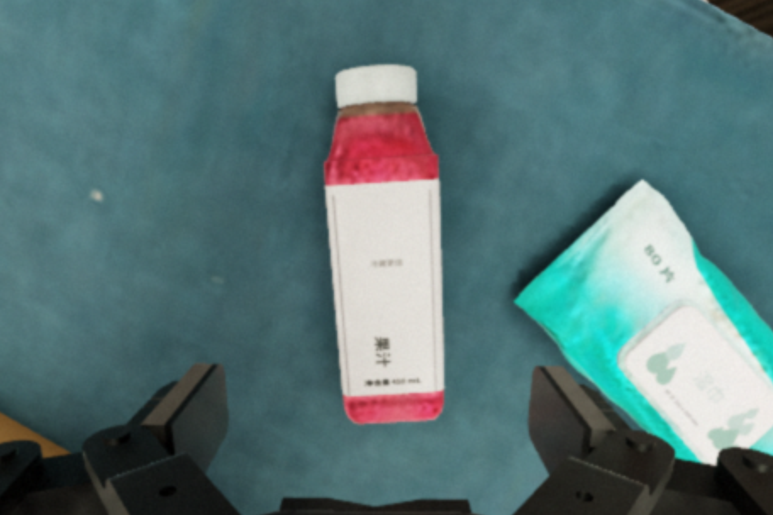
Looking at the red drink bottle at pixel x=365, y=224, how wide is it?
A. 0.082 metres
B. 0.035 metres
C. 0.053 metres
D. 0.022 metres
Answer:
C
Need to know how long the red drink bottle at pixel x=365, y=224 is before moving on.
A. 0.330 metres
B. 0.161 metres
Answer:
B
